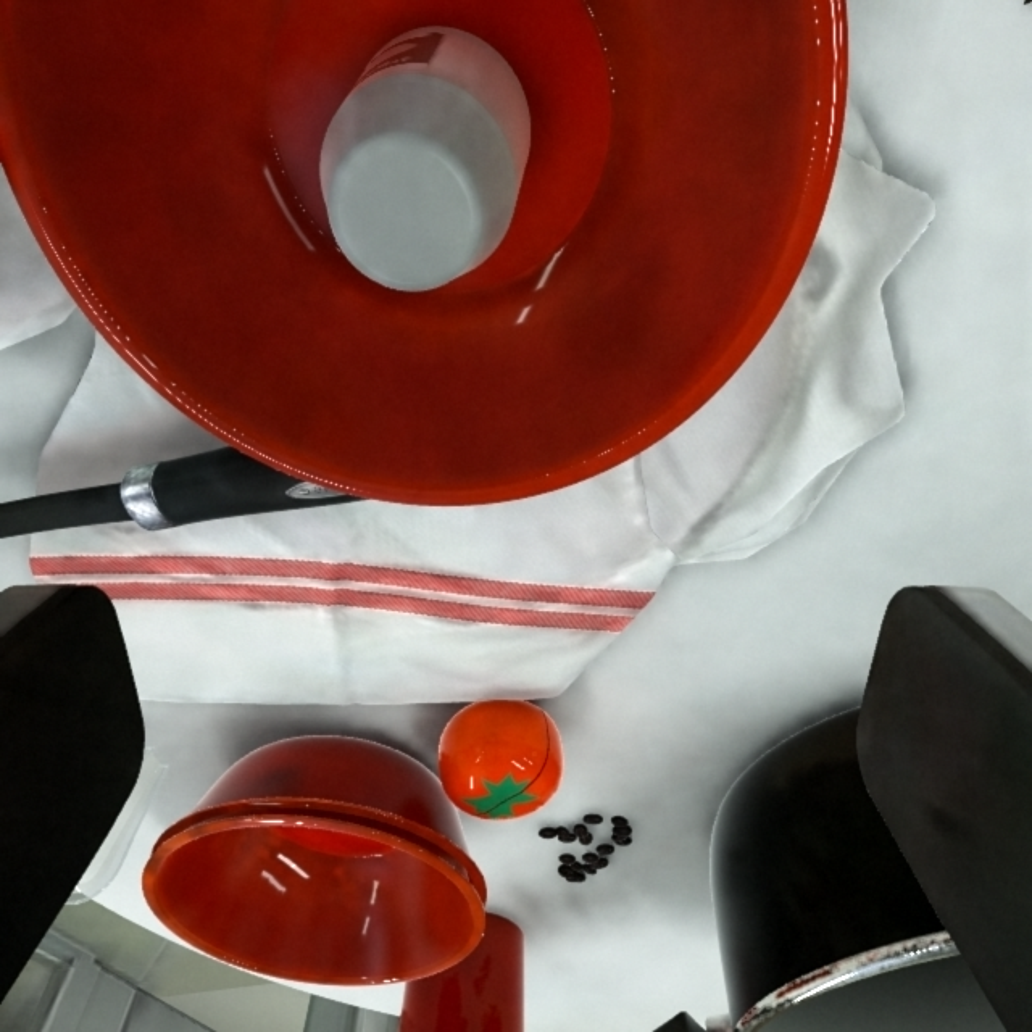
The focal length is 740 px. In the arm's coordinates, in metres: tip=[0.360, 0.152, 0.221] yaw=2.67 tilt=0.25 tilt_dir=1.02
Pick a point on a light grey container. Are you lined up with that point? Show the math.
Light grey container: pixel (407, 186)
Going straight down, the gripper lands at: (522, 192)
Gap right in the picture ≈ -0.019 m
Gap up in the picture ≈ 0.020 m
Picture right, in the arm's axes = (cos(yaw), sin(yaw)) = (cos(2.67), sin(2.67)) = (-0.891, 0.454)
Picture up, in the arm's axes = (-sin(yaw), cos(yaw)) = (-0.454, -0.891)
Move = gap right × picture right + gap up × picture up = -0.019 × (-0.891, 0.454) + 0.020 × (-0.454, -0.891) = (0.008, -0.026) m
Target = tip + move = (0.360, 0.152) + (0.008, -0.026) = (0.368, 0.126) m
Distance to move = √(0.008² + (-0.026)²) = 0.027 m
Lined up (within 0.02 m)? 0.027 ≥ 0.02, so no
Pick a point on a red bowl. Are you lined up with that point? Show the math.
Red bowl: pixel (384, 787)
Going straight down, the gripper lands at: (522, 192)
Gap right in the picture ≈ -0.060 m
Gap up in the picture ≈ -0.252 m
Picture right, in the arm's axes = (cos(yaw), sin(yaw)) = (cos(2.67), sin(2.67)) = (-0.891, 0.454)
Picture up, in the arm's axes = (-sin(yaw), cos(yaw)) = (-0.454, -0.891)
Move = gap right × picture right + gap up × picture up = -0.060 × (-0.891, 0.454) + (-0.252) × (-0.454, -0.891) = (0.168, 0.197) m
Target = tip + move = (0.360, 0.152) + (0.168, 0.197) = (0.528, 0.349) m
Distance to move = √(0.168² + 0.197²) = 0.259 m
Lined up (within 0.02 m)? 0.259 ≥ 0.02, so no
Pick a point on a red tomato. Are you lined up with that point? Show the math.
Red tomato: pixel (520, 774)
Going straight down, the gripper lands at: (522, 192)
Gap right in the picture ≈ 0.001 m
Gap up in the picture ≈ -0.234 m
Picture right, in the arm's axes = (cos(yaw), sin(yaw)) = (cos(2.67), sin(2.67)) = (-0.891, 0.454)
Picture up, in the arm's axes = (-sin(yaw), cos(yaw)) = (-0.454, -0.891)
Move = gap right × picture right + gap up × picture up = 0.001 × (-0.891, 0.454) + (-0.234) × (-0.454, -0.891) = (0.105, 0.209) m
Target = tip + move = (0.360, 0.152) + (0.105, 0.209) = (0.465, 0.361) m
Distance to move = √(0.105² + 0.209²) = 0.234 m
Lined up (within 0.02 m)? 0.234 ≥ 0.02, so no
